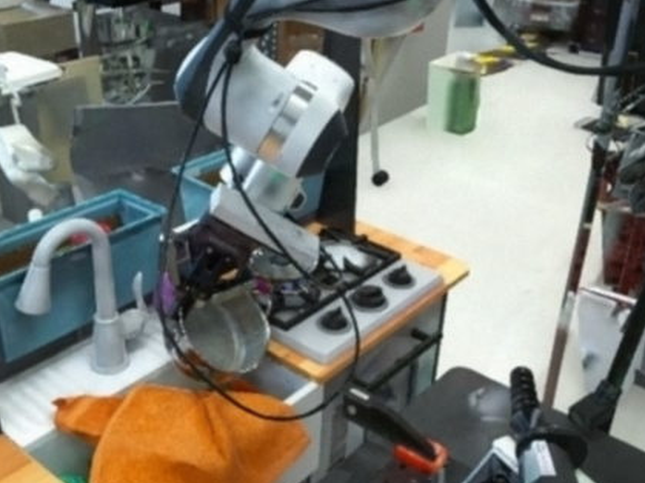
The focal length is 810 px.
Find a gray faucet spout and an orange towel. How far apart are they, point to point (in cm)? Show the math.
Gray faucet spout: pixel (25, 303), depth ≈ 89.9 cm
Orange towel: pixel (137, 434), depth ≈ 89.4 cm
Gap across the image ≈ 19.1 cm
Depth gap = 89.9 - 89.4 = 0.5 cm
Distance = sqrt(gap across the image^2 + depth gap^2) = sqrt(19.1^2 + 0.5^2) = 19.1 cm
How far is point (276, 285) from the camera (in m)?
1.115
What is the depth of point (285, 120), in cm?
80.9
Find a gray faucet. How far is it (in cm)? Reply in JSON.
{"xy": [105, 336], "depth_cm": 99.9}
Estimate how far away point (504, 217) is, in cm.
275.5
